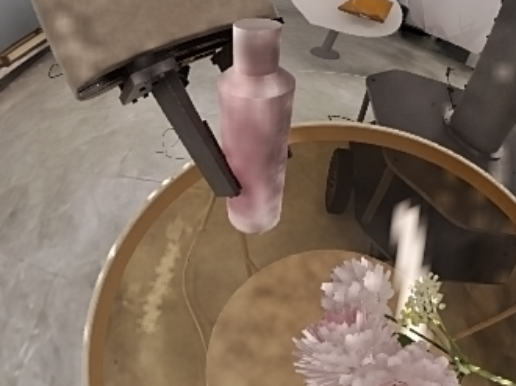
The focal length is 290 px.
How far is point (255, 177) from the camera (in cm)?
16.6
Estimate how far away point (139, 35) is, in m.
0.11
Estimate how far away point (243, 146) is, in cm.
14.7
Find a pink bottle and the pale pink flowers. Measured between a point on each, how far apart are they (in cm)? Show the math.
Pink bottle: at (243, 96), depth ≈ 12.3 cm
Pale pink flowers: at (419, 385), depth ≈ 13.1 cm
Gap in the image plane ≈ 17.1 cm
Depth gap = 13.1 - 12.3 = 0.8 cm
Total distance = √(gap in the image plane² + depth gap²) = √(17.1² + 0.8²) = 17.1 cm
